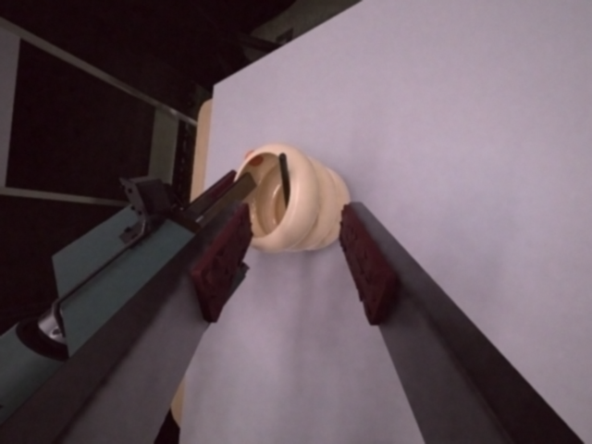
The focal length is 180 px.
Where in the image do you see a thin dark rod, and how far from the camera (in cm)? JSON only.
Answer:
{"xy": [282, 156], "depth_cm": 11.8}

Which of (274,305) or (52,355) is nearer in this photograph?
(52,355)

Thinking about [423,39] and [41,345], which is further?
[423,39]

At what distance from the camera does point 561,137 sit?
133 millimetres

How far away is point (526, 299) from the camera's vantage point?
0.137 meters

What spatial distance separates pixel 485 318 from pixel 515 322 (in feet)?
0.055

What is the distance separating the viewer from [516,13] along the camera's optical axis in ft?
0.489

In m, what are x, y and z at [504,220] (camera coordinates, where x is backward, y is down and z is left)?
(-0.146, -0.001, -0.168)

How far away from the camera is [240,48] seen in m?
1.382

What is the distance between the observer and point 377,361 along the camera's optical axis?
0.626 feet

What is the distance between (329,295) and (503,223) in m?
0.173

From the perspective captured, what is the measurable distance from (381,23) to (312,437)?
0.504 meters

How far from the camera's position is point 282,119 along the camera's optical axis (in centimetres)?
28.5

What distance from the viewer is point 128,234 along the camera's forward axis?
13.5 cm

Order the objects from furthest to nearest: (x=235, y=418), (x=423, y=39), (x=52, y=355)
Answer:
(x=235, y=418), (x=423, y=39), (x=52, y=355)

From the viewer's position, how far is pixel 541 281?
13.4cm

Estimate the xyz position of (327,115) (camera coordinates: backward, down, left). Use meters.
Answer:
(-0.241, -0.141, -0.042)

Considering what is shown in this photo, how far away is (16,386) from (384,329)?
182 mm
